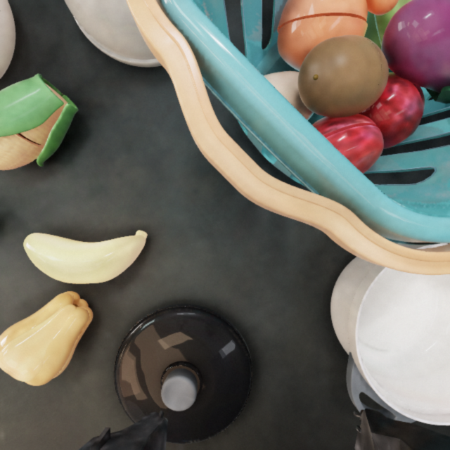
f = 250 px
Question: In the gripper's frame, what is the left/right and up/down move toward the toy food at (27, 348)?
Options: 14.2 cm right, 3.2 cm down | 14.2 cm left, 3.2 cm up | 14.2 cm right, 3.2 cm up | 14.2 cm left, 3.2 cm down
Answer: 14.2 cm left, 3.2 cm down

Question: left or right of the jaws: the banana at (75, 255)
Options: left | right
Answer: left

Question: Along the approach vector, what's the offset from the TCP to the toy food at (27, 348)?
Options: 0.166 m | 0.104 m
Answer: 0.104 m

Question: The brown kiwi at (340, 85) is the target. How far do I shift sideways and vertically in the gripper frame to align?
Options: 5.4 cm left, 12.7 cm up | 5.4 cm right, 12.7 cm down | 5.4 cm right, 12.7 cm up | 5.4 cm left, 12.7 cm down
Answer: 5.4 cm right, 12.7 cm up

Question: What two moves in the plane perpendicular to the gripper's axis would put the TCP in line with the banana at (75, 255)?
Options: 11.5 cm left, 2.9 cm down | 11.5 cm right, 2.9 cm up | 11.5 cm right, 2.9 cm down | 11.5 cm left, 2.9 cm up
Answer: 11.5 cm left, 2.9 cm up

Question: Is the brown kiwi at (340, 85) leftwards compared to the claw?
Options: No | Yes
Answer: No

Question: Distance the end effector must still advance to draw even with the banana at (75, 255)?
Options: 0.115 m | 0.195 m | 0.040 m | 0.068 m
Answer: 0.115 m

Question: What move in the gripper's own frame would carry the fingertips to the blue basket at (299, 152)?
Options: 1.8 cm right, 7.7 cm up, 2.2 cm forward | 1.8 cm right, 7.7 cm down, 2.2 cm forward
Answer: 1.8 cm right, 7.7 cm up, 2.2 cm forward

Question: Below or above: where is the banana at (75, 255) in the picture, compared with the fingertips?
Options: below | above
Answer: above

